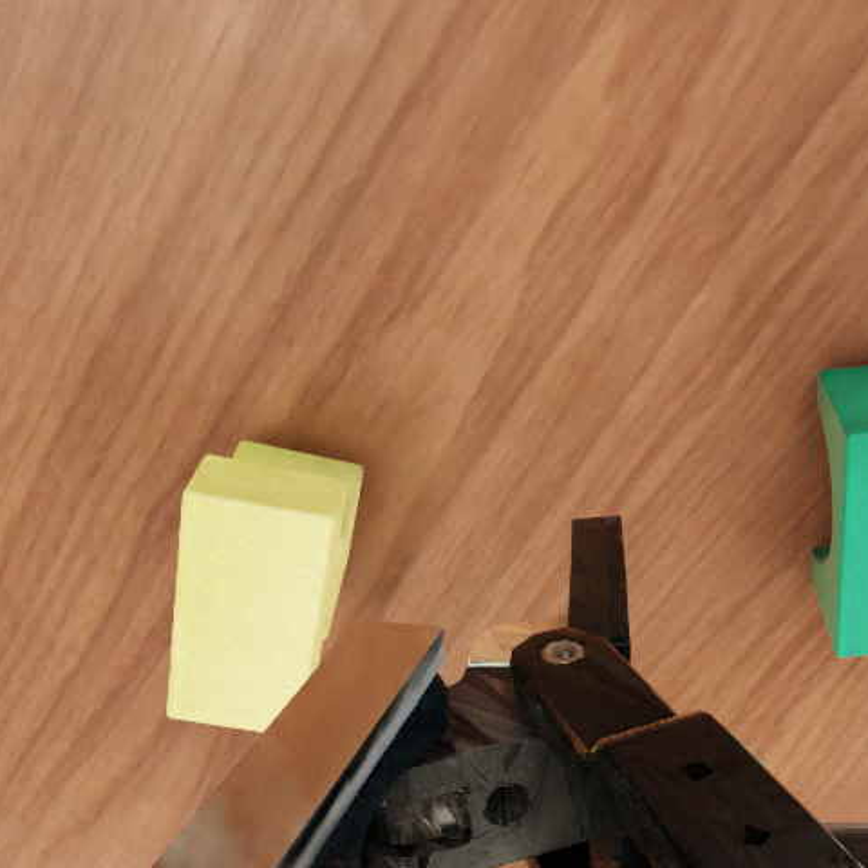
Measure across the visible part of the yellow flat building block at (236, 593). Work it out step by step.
Physical span ~ 3.0 cm
Edge pixels: (175, 583), (327, 608)
Span in the image = sqrt((327 - 175)**2 + (608 - 583)**2) = 154 px
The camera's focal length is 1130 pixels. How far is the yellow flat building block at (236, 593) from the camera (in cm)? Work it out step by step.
Depth = focal length * physical span / span in the image = 1130 * 3.0 / 154 = 22.0 cm
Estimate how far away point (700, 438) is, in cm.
26.1
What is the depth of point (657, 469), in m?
0.27
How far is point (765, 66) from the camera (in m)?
0.22
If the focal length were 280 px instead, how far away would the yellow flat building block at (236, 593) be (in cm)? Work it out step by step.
Depth = focal length * physical span / span in the image = 280 * 3.0 / 154 = 5.5 cm
